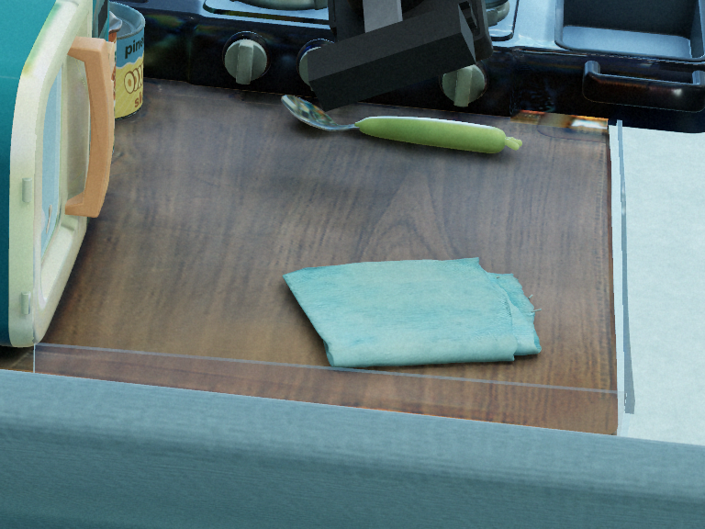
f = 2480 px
1. farther from camera: the spoon at pixel (399,131) than the blue cloth at pixel (486,322)?
Options: Yes | No
Yes
2. farther from camera: the surface at (17,446) than the surface at (88,156)?
Options: No | Yes
No
3. farther from camera: the surface at (99,72) than the surface at (439,149)?
Options: No | Yes
No
4. What is the distance between the camera and the surface at (339,16)?
Options: 0.9 m | 1.5 m
1.5 m
5. Estimate depth: the surface at (423,62).
Options: 1.4 m | 0.3 m | 0.6 m
1.4 m
